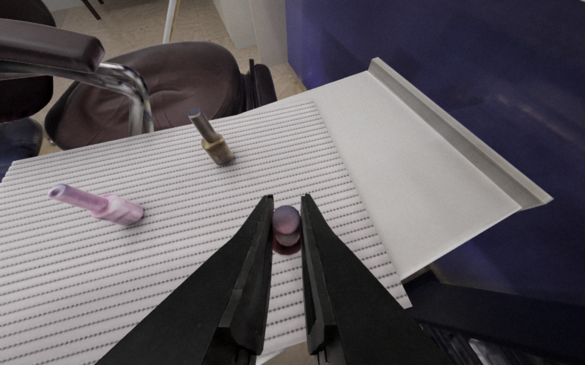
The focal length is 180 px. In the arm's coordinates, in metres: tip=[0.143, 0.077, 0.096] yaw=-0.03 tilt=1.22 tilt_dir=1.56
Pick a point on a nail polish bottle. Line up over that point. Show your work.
Nail polish bottle: pixel (220, 159)
Going straight down, the gripper lands at: (289, 214)
Gap right in the picture ≈ -0.090 m
Gap up in the picture ≈ 0.089 m
Picture right, in the arm's axes = (cos(yaw), sin(yaw)) = (cos(-0.03), sin(-0.03)) = (1.000, -0.030)
Picture up, in the arm's axes = (-sin(yaw), cos(yaw)) = (0.030, 1.000)
Move = gap right · picture right + gap up · picture up = -0.090 · (1.000, -0.030) + 0.089 · (0.030, 1.000) = (-0.087, 0.092) m
Target = tip + move = (0.143, 0.077) + (-0.087, 0.092) = (0.056, 0.169) m
Distance to move = √((-0.087)² + 0.092²) = 0.127 m
Lined up before moving (within 0.02 m)? 0.127 ≥ 0.02, so no
